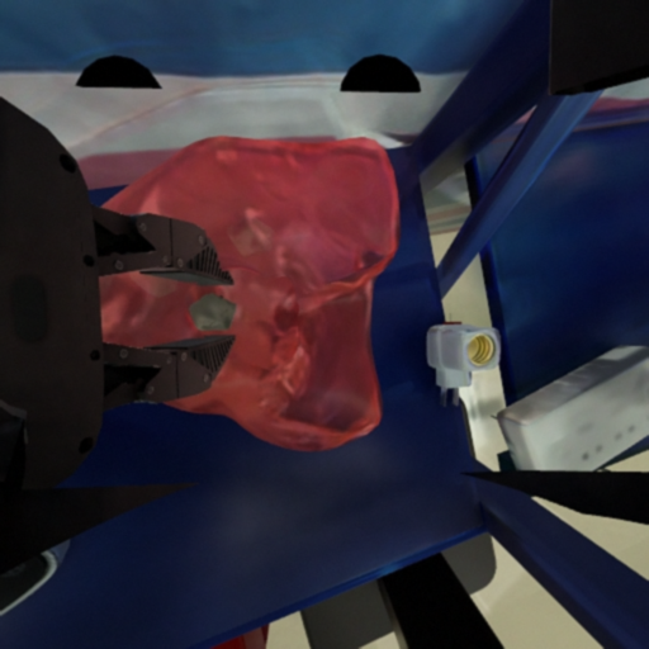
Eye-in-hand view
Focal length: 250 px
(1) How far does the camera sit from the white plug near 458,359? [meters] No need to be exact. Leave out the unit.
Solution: 0.21
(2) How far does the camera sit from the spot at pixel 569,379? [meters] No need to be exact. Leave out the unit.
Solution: 0.26
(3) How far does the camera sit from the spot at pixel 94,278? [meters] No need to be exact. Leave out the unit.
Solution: 0.07
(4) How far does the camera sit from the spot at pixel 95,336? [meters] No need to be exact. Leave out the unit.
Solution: 0.07
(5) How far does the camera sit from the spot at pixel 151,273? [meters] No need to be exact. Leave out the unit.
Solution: 0.13
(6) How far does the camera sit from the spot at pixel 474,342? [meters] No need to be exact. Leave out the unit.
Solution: 0.23
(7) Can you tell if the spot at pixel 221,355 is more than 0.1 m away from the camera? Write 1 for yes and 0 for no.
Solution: 1
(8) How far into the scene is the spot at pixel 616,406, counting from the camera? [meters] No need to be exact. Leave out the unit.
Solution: 0.24
